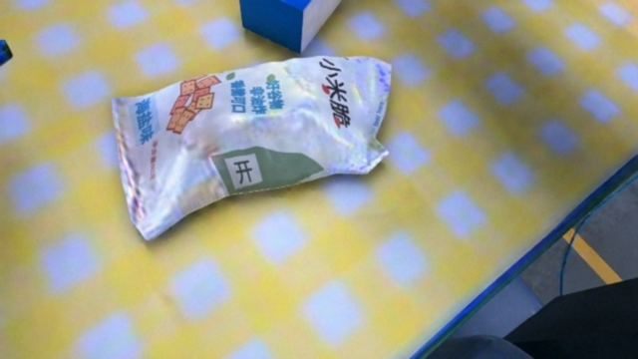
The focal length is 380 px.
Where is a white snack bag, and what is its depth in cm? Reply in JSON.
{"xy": [160, 157], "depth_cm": 22.0}
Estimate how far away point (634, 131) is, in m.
0.291
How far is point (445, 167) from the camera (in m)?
0.262
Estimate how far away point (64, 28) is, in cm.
28.5
